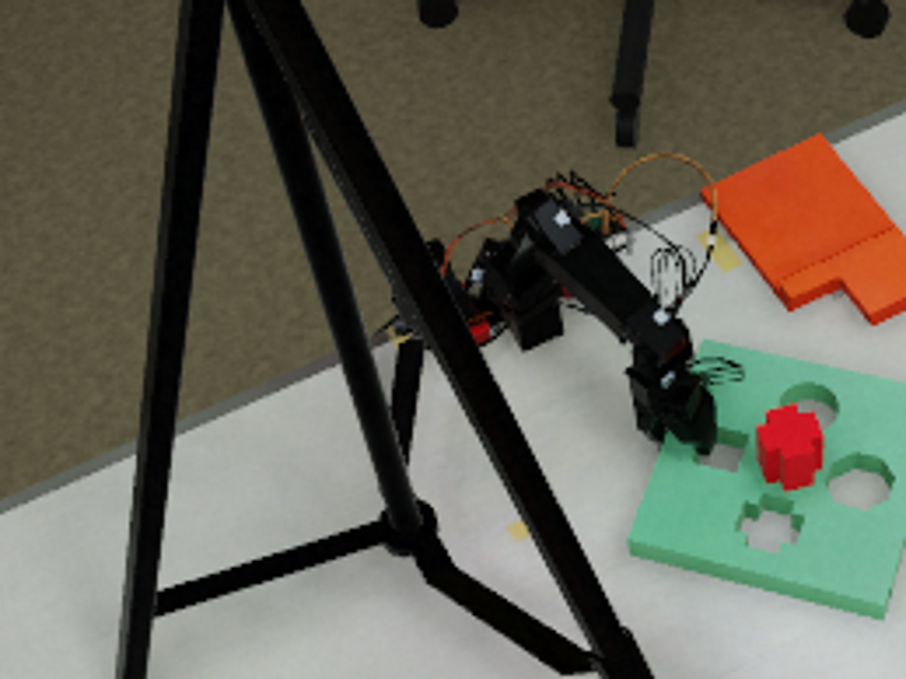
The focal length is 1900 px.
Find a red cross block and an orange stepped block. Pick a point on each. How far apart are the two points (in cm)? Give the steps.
Red cross block: pixel (799, 460), depth: about 123.2 cm
Orange stepped block: pixel (785, 232), depth: about 140.9 cm
Gap in the image plane: about 15.8 cm
Depth gap = 140.9 - 123.2 = 17.7 cm
Total distance = sqrt(gap in the image plane^2 + depth gap^2) = sqrt(15.8^2 + 17.7^2) = 23.7 cm
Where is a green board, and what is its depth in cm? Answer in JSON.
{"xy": [844, 558], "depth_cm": 122.5}
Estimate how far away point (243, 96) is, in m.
2.64
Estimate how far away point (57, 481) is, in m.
1.38
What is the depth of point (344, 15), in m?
2.71
